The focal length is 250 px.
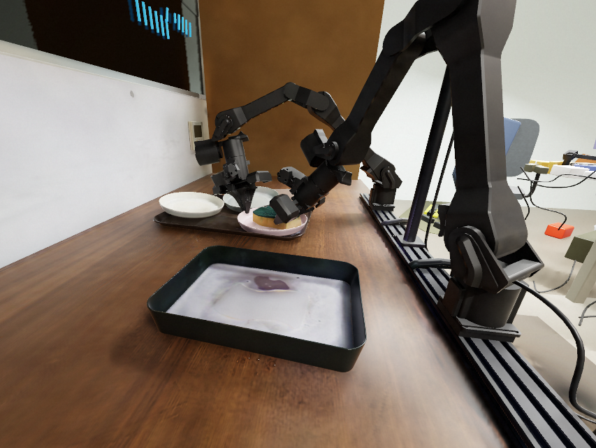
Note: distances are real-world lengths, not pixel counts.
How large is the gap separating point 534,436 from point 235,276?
373mm

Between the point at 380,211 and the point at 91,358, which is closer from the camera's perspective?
the point at 91,358

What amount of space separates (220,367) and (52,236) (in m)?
0.518

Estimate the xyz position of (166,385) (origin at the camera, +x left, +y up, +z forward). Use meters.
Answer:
(0.138, -0.167, 0.251)

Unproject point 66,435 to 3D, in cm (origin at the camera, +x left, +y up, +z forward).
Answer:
(20.1, -18.2, 20.2)

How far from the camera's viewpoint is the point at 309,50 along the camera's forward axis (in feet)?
3.702

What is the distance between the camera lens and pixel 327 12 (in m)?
1.075

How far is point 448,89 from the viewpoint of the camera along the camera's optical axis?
18.38 inches

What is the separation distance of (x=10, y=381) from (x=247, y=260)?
0.312 m

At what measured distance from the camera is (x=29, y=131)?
44.7 centimetres

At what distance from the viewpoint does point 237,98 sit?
1214 millimetres

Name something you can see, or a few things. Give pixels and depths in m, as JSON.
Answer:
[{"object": "thin black rod", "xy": [443, 171], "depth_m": 0.500}, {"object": "cream-white plate", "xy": [186, 204], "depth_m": 0.758}, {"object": "black rectangular tray", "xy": [207, 293], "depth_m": 0.376}]

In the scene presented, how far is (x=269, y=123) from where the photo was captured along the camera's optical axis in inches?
49.31

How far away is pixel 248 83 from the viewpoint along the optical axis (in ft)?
3.897

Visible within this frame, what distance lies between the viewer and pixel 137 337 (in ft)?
0.992

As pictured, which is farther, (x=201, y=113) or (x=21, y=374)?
(x=201, y=113)

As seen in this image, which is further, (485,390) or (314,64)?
(314,64)

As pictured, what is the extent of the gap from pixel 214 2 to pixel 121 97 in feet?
2.421
